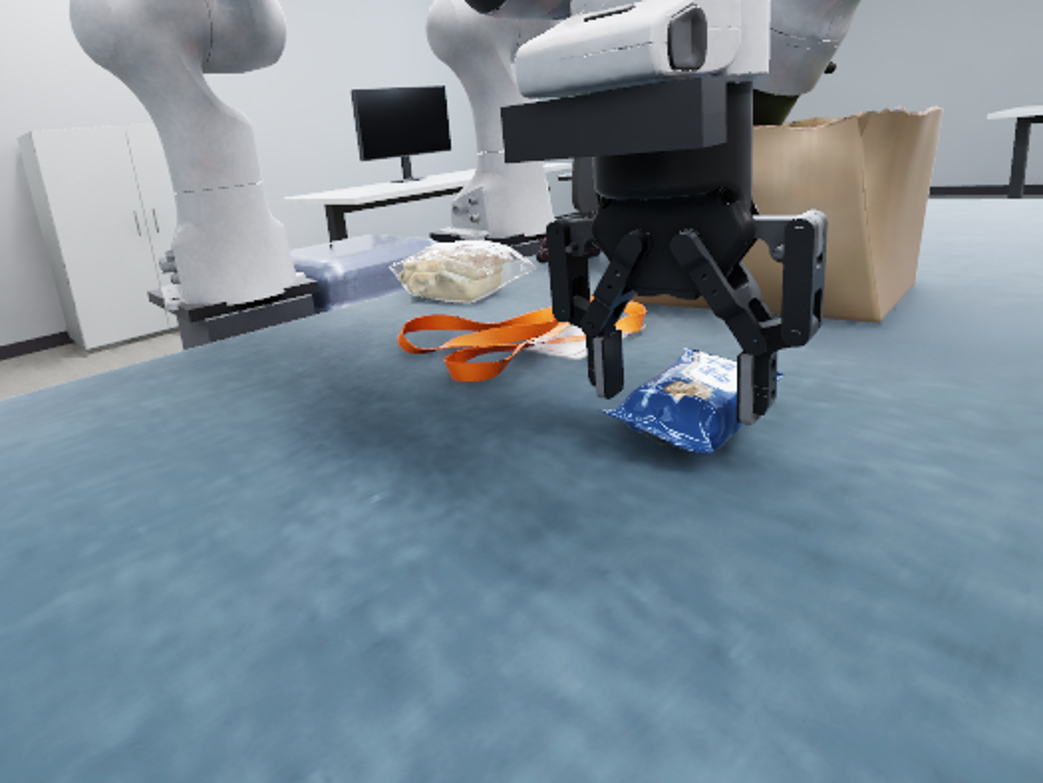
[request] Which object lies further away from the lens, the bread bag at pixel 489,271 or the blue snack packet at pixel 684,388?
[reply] the bread bag
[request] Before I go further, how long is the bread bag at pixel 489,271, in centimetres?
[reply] 15.7 cm
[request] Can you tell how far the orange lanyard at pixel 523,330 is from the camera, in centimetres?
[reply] 56.7 cm
